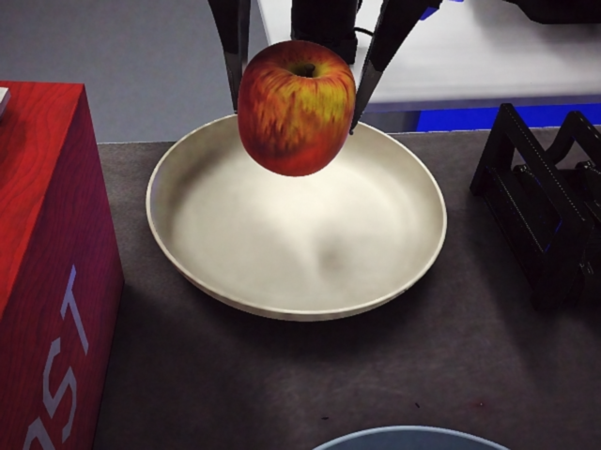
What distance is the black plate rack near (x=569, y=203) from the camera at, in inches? 13.4
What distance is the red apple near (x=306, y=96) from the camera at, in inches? 12.5
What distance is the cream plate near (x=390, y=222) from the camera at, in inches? 16.7
